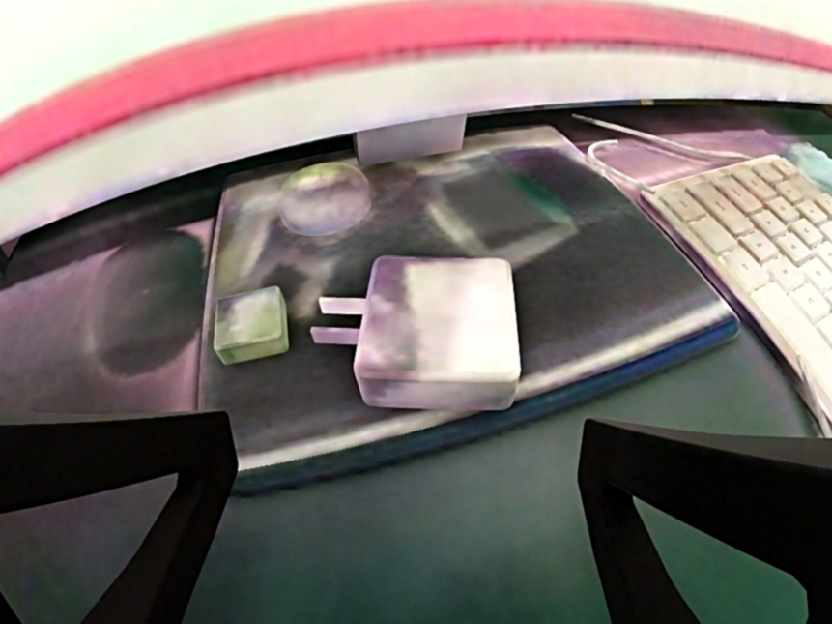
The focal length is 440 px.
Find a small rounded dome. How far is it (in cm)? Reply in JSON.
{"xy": [322, 212], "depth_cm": 17.3}
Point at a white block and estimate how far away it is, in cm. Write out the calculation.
Location: (412, 321)
Endpoints: (310, 330), (516, 334)
Size in pixels = √((516 - 310)² + (334 - 330)²) = 206 px
Real size ≈ 6.1 cm
Depth = focal length · real size / size in pixels = 440 · 6.1 / 206 = 13.0 cm
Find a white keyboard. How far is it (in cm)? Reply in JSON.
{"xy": [760, 227], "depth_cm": 18.4}
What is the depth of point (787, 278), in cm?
16.1
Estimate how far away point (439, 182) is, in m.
0.21
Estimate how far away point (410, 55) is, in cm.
9.3
